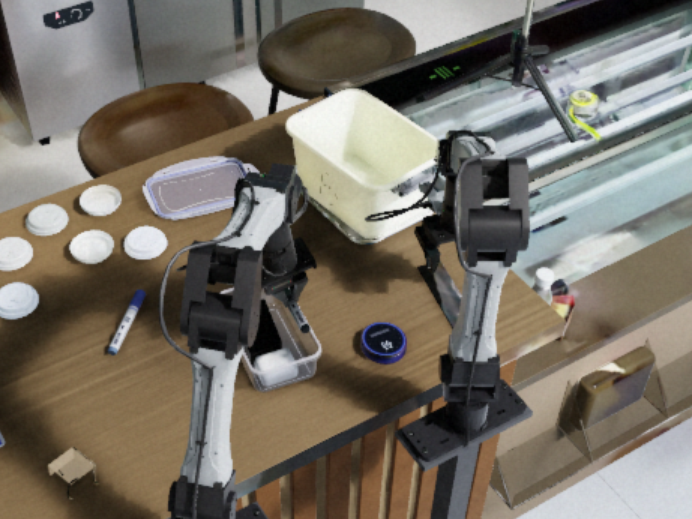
How far back from the small beige holder at pixel [63, 465] is the black tripod stand at pixel [520, 60] along the optical axis in meters? Answer in JSON. Answer: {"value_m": 0.63}
How far away from the viewer does the white cup lid at pixel [8, 252] sit in meters? Answer in JSON. Answer: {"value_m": 1.88}
Quick one: depth of pixel [317, 125] in meters? Answer in JSON. Answer: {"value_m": 2.02}
At what distance from the camera does pixel [514, 189] appear in meters? Answer in JSON. Answer: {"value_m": 1.38}
